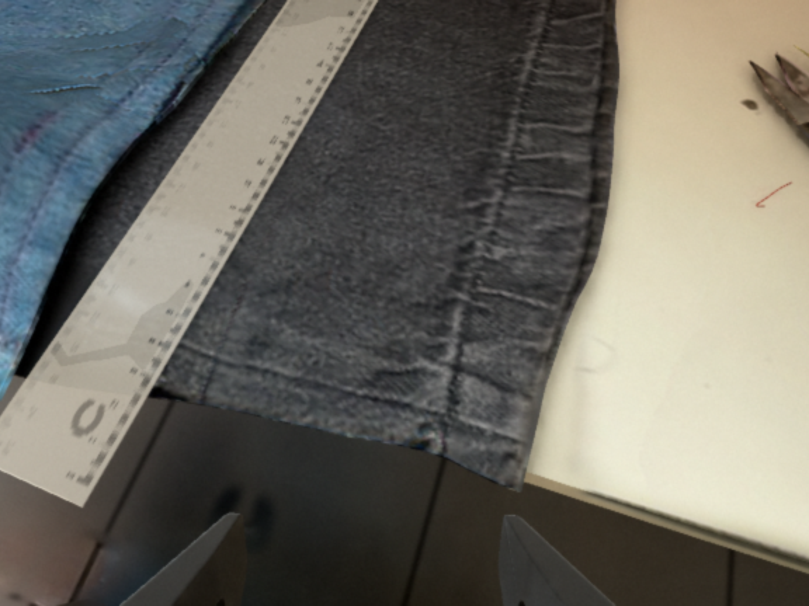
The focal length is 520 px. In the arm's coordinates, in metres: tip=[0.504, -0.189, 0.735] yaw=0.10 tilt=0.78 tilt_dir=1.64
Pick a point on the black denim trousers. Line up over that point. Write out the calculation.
Black denim trousers: at (441, 149)
Spot straight below the gripper: (362, 536)
Error right in the picture: about 0.024 m
Error up in the picture: about 0.126 m
Picture right, in the arm's axes = (cos(yaw), sin(yaw)) = (cos(0.10), sin(0.10)) = (0.995, 0.100)
Picture up, in the arm's axes = (-sin(yaw), cos(yaw)) = (-0.100, 0.995)
Move = error right * picture right + error up * picture up = 0.024 * (0.995, 0.100) + 0.126 * (-0.100, 0.995) = (0.011, 0.128) m
Target = tip + move = (0.504, -0.189) + (0.011, 0.128) = (0.515, -0.061) m
Distance to move = sqrt(0.011^2 + 0.128^2) = 0.128 m
Lined up to begin with (within 0.02 m)? 0.128 >= 0.02, so no
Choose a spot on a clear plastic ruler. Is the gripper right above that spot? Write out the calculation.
Clear plastic ruler: at (169, 272)
Spot straight below the gripper: (362, 536)
Error right in the picture: about -0.063 m
Error up in the picture: about 0.074 m
Picture right, in the arm's axes = (cos(yaw), sin(yaw)) = (cos(0.10), sin(0.10)) = (0.995, 0.100)
Picture up, in the arm's axes = (-sin(yaw), cos(yaw)) = (-0.100, 0.995)
Move = error right * picture right + error up * picture up = -0.063 * (0.995, 0.100) + 0.074 * (-0.100, 0.995) = (-0.070, 0.067) m
Target = tip + move = (0.504, -0.189) + (-0.070, 0.067) = (0.434, -0.122) m
Distance to move = sqrt((-0.070)^2 + 0.067^2) = 0.097 m
Lined up (within 0.02 m)? 0.097 >= 0.02, so no
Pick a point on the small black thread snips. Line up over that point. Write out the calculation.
Small black thread snips: at (799, 105)
Spot straight below the gripper: (362, 536)
Error right in the picture: about 0.161 m
Error up in the picture: about 0.152 m
Picture right, in the arm's axes = (cos(yaw), sin(yaw)) = (cos(0.10), sin(0.10)) = (0.995, 0.100)
Picture up, in the arm's axes = (-sin(yaw), cos(yaw)) = (-0.100, 0.995)
Move = error right * picture right + error up * picture up = 0.161 * (0.995, 0.100) + 0.152 * (-0.100, 0.995) = (0.145, 0.167) m
Target = tip + move = (0.504, -0.189) + (0.145, 0.167) = (0.649, -0.022) m
Distance to move = sqrt(0.145^2 + 0.167^2) = 0.221 m
Lined up to begin with (within 0.02 m)? 0.221 >= 0.02, so no
